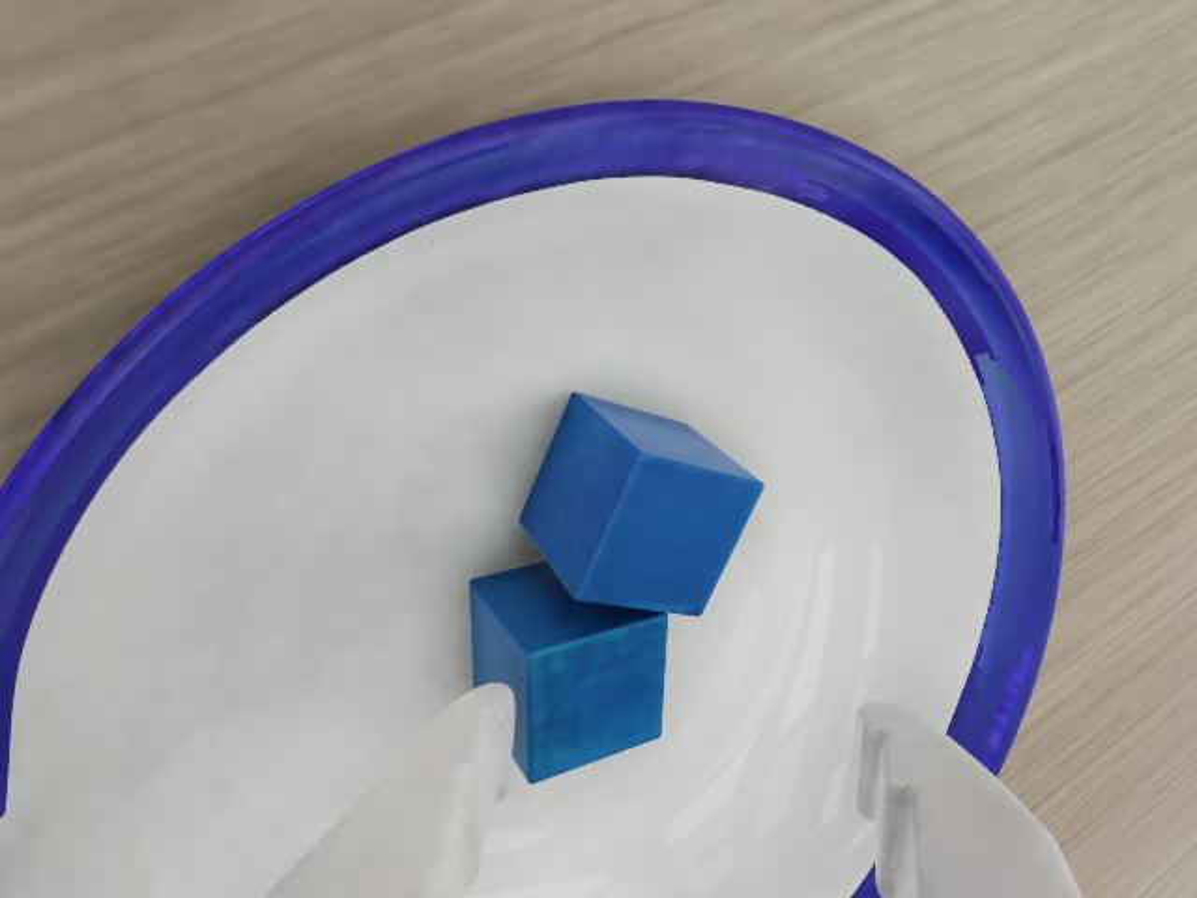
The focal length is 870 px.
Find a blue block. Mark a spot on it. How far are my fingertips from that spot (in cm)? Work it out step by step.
Where the fingertips would meet: pixel (662, 720), depth ~ 10.1 cm
Blue block: pixel (644, 485), depth ~ 9.8 cm
Ahead = object depth - fingertip depth = 9.8 - 10.1 = -0.3 cm
Right of the fingertips ~ -0.2 cm
Down from the fingertips ~ -2.7 cm
Total distance = sqrt(ahead**2 + right**2 + down**2) = sqrt((-0.3)**2 + (-0.2)**2 + (-2.7)**2) = 2.7 cm
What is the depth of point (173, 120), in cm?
9.2
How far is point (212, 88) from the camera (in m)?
0.093
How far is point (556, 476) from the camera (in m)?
0.111
